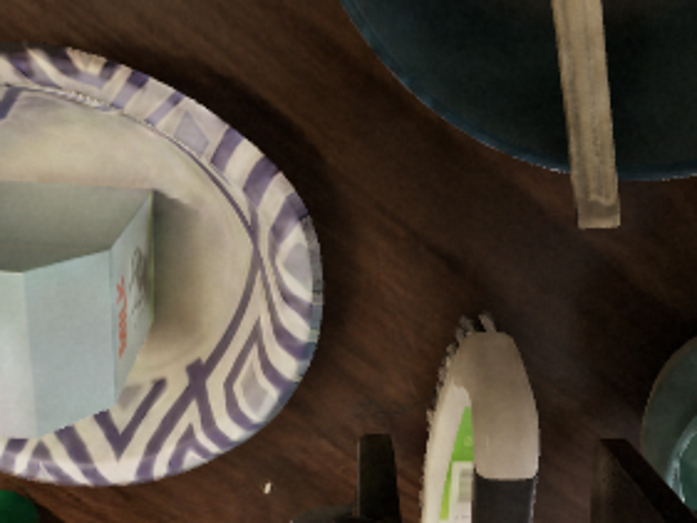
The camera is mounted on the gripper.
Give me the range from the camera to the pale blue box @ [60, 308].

The pale blue box @ [60, 308] sits about 20.3 cm away.

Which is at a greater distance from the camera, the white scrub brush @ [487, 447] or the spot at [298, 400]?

The spot at [298, 400].

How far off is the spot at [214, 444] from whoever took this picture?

Estimated at 26.0 cm.

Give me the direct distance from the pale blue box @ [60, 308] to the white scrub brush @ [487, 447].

Best guess: 13.0 cm.

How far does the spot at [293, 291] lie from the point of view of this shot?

About 23.8 cm.

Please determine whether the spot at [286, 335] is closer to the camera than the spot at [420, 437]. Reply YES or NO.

YES

